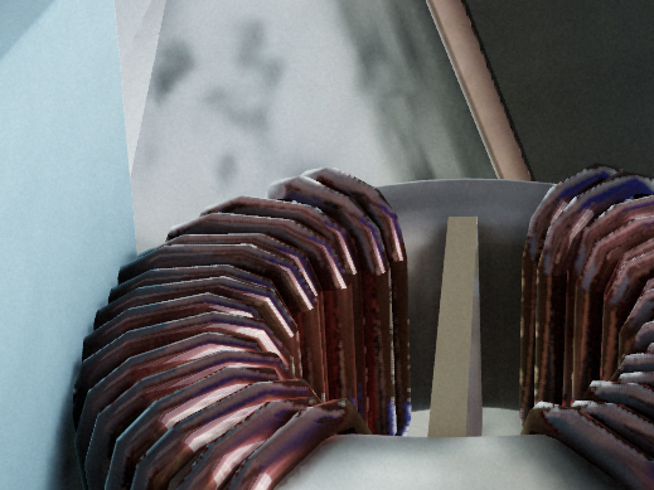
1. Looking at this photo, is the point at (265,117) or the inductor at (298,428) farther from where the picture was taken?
point at (265,117)
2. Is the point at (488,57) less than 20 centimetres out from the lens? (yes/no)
yes
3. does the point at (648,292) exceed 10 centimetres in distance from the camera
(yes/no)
no
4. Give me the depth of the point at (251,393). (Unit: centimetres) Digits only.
6.0
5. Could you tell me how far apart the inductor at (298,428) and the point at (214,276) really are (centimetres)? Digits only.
1.4
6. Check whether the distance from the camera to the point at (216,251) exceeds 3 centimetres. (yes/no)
yes
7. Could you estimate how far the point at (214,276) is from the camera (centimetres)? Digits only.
6.9
